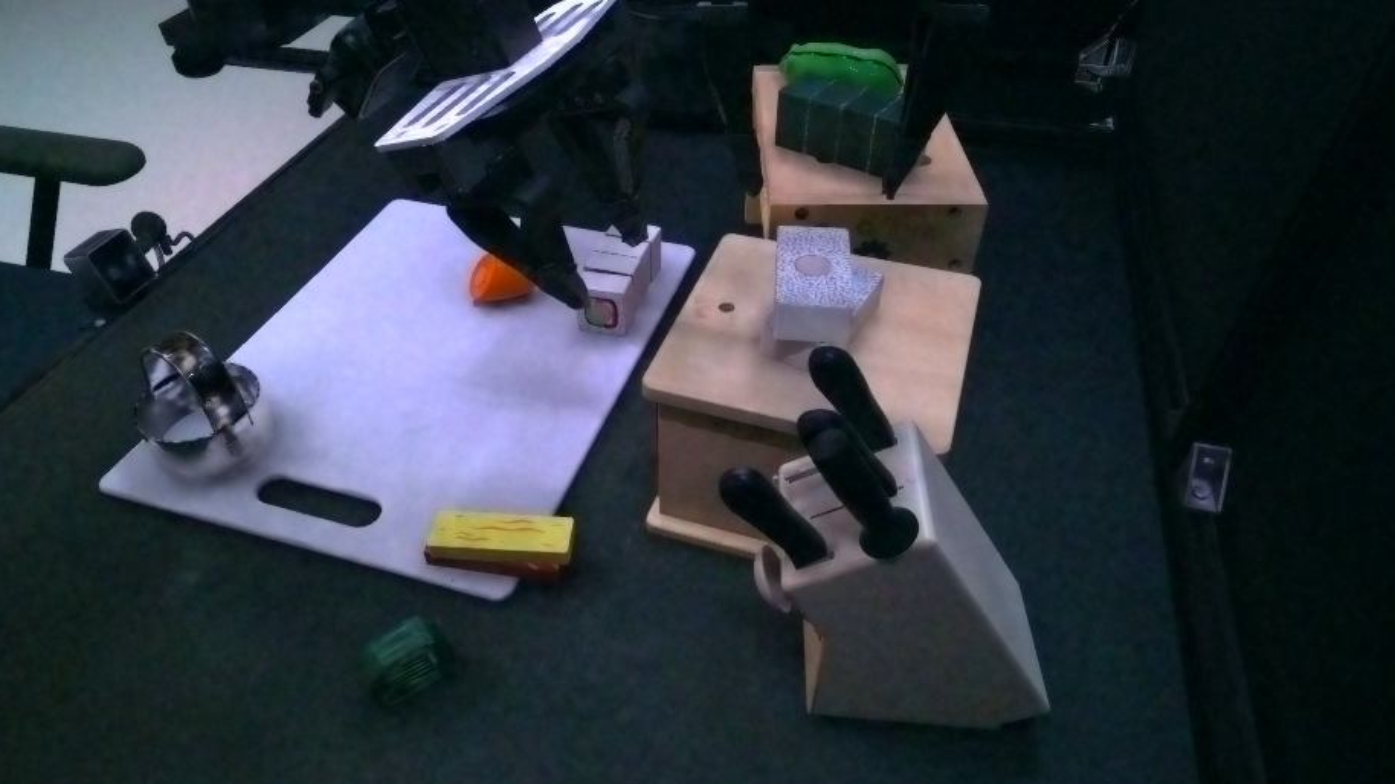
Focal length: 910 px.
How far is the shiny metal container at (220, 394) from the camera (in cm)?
52.7
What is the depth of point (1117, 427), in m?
0.576
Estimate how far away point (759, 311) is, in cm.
48.8
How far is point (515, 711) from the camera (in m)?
0.442
